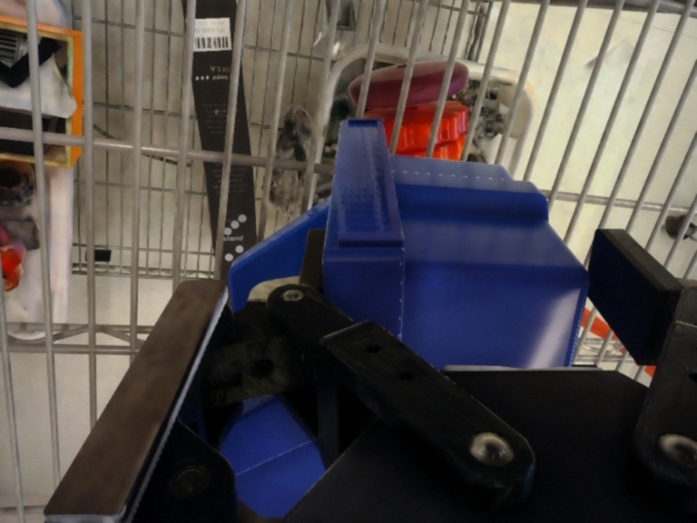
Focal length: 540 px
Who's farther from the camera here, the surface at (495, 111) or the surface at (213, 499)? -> I'd go with the surface at (495, 111).
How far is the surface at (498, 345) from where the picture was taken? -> 15.0 cm from the camera.
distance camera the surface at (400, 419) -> Looks like 8.0 cm.
